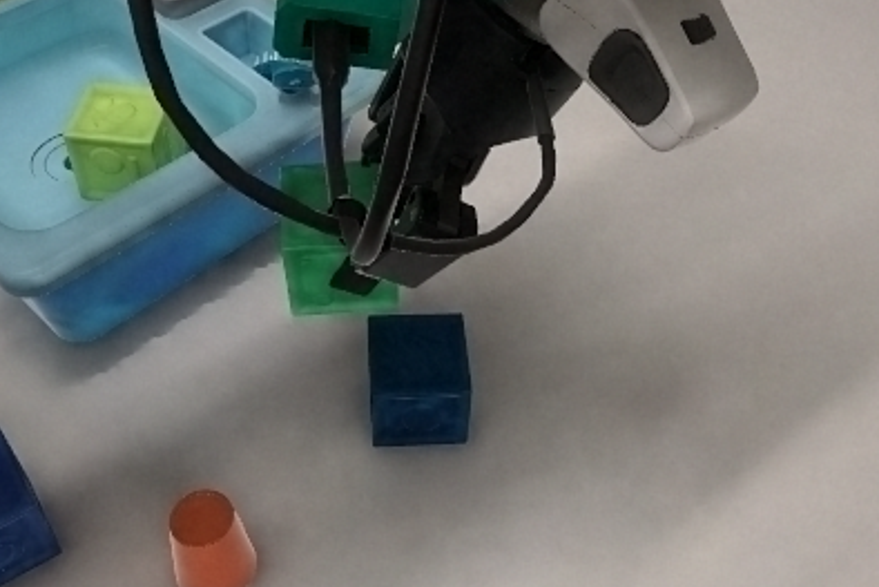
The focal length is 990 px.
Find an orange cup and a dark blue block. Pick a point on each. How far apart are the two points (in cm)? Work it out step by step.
Orange cup: at (201, 543), depth ≈ 46.8 cm
Dark blue block: at (411, 409), depth ≈ 54.1 cm
Offset across the image ≈ 11.0 cm
Depth offset = 54.1 − 46.8 = 7.3 cm
Straight-line distance = √(offset across the image² + depth offset²) = √(11.0² + 7.3²) = 13.2 cm
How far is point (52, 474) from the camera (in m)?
0.548
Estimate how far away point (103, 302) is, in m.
0.587
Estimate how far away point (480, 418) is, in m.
0.582
